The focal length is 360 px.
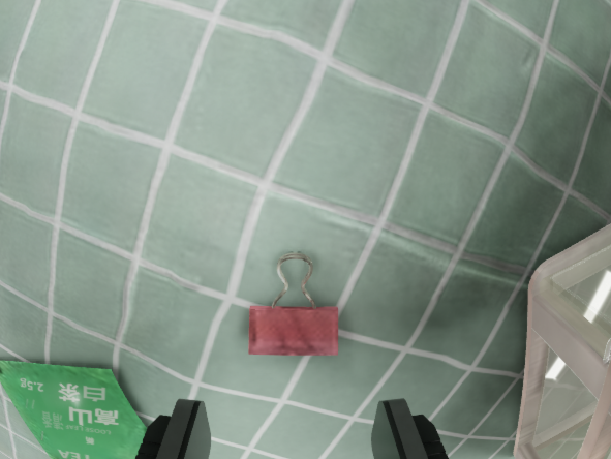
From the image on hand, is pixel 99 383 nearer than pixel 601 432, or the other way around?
pixel 601 432

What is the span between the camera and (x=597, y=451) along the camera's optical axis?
0.319 ft

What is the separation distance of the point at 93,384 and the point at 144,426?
1.37 inches

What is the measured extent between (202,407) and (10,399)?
0.584 ft

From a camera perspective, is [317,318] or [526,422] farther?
[526,422]

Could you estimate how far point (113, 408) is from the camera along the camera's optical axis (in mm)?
153

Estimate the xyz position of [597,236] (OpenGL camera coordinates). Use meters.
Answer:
(0.137, -0.006, -0.132)

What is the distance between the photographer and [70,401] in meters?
0.149

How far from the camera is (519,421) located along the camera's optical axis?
0.172 metres

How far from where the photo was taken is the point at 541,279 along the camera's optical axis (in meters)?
0.136

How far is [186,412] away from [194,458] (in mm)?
13

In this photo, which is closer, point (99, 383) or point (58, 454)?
point (99, 383)

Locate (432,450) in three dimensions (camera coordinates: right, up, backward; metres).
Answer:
(0.033, -0.056, -0.077)

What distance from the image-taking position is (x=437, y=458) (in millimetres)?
74

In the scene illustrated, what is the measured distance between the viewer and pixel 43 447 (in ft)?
0.555

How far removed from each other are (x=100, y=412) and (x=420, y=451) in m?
0.161

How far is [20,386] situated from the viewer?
0.150 m

